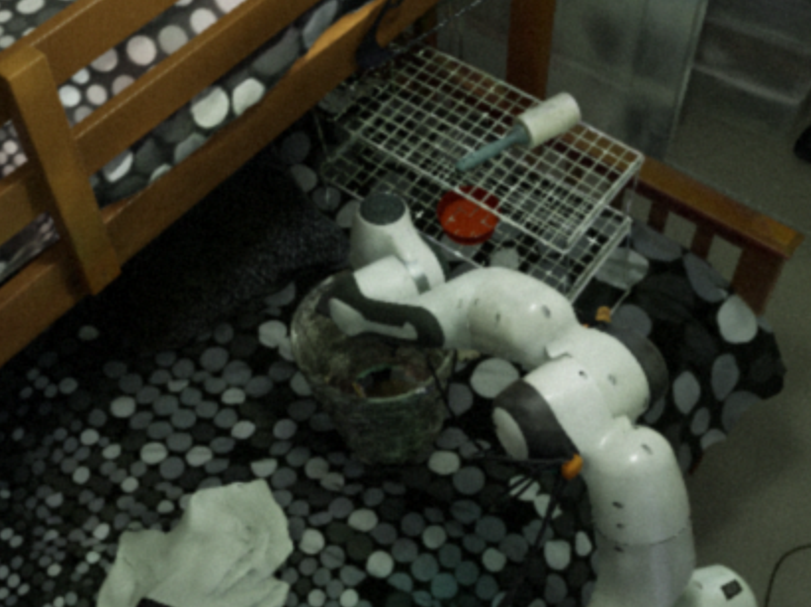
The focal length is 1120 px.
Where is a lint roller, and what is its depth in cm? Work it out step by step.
Pixel: (529, 123)
Edge pixels: (458, 167), (577, 103)
Span in pixels = √((577 - 458)² + (167 - 103)²) = 135 px
Actual span ≈ 23.5 cm
Distance from the camera = focal length · actual span / span in pixels = 1120 · 23.5 / 135 = 195.0 cm
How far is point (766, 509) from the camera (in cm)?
270.2
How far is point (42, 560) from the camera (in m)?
1.852
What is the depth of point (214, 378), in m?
2.094
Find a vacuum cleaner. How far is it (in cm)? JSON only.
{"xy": [804, 153], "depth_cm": 335.2}
